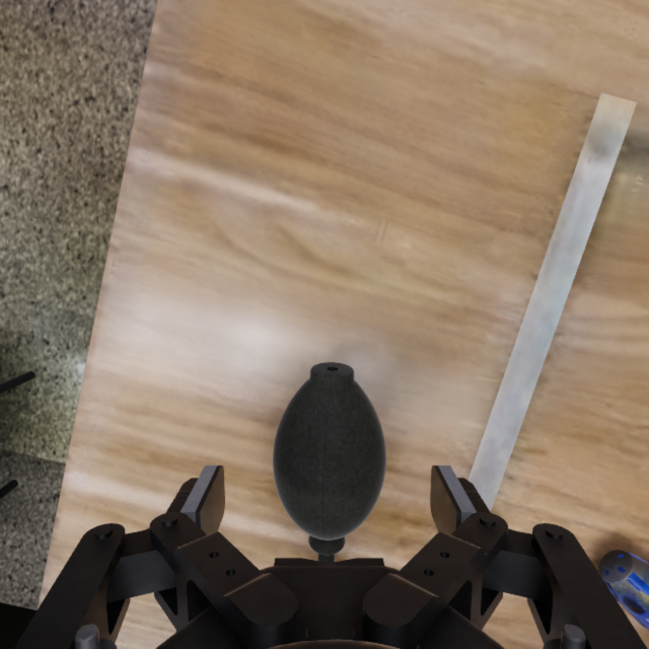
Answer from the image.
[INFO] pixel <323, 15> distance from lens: 8.6 inches
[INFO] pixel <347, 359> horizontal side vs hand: right
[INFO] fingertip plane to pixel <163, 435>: 2.0 inches
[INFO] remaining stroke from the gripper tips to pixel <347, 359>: 2.1 inches
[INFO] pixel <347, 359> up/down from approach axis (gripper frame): up by 1.6 inches
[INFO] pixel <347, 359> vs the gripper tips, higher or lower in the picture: higher
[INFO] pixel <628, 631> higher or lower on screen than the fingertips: lower
